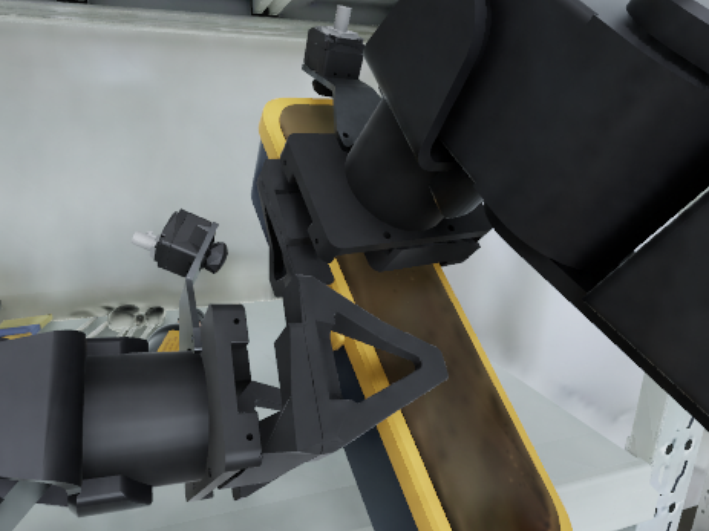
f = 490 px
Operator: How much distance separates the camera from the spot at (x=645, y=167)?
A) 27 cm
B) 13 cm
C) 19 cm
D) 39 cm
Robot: B
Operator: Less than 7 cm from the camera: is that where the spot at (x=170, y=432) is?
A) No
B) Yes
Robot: A
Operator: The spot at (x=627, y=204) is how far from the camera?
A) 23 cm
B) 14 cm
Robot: B
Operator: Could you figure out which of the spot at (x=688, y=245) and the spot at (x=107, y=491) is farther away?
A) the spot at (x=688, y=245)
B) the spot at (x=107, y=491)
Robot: B
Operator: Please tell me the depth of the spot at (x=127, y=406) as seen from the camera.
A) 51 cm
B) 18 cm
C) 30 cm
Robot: B
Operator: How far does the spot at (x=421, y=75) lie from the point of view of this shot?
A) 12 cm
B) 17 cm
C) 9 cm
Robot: B
